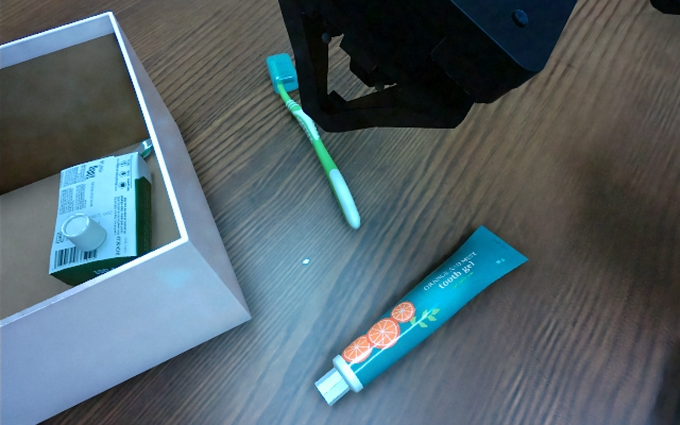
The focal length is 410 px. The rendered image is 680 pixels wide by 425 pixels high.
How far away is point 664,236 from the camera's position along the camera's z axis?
0.260 m

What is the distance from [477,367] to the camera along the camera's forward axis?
0.226m

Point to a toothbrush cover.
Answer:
(279, 72)

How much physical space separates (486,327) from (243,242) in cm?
16.3

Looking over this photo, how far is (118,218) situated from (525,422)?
264mm

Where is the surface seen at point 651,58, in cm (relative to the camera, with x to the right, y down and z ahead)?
(26.8, -13.2, 34.9)

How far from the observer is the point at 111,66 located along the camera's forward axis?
27.6 centimetres

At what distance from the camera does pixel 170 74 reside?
38.0 cm

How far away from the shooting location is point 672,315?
23.4 centimetres

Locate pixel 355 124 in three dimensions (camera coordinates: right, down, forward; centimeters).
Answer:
(0.6, -3.4, 15.8)

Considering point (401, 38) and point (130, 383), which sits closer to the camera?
point (401, 38)

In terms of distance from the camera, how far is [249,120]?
340mm

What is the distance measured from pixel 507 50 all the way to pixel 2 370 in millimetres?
217

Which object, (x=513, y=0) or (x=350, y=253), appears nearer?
(x=513, y=0)

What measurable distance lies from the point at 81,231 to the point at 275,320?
124 mm

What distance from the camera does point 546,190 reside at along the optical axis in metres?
0.284

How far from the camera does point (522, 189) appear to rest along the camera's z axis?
11.27 inches

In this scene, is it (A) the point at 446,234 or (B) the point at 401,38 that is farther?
(A) the point at 446,234
